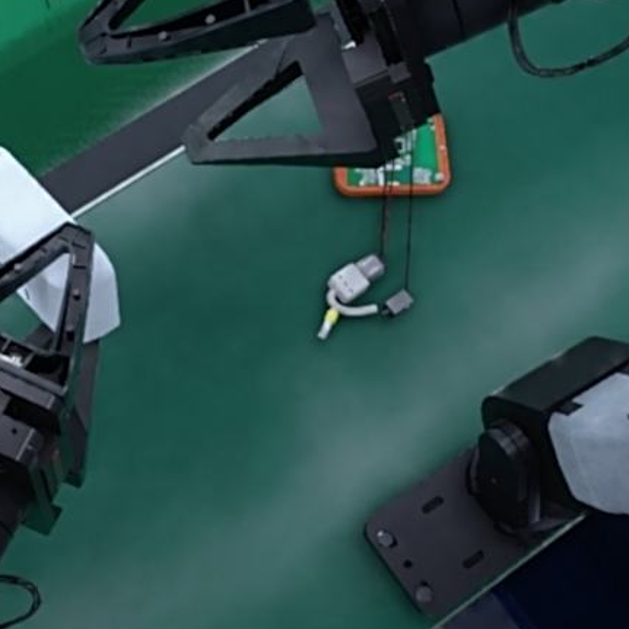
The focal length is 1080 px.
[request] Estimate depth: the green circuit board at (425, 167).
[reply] 0.762 metres
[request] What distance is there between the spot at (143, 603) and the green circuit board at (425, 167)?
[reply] 0.350 metres
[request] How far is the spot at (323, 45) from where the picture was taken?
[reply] 0.453 metres
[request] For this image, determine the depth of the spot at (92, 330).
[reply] 0.458 metres
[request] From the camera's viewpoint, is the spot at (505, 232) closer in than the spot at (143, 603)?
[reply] No
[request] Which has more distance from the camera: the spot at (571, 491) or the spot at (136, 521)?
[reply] The spot at (136, 521)
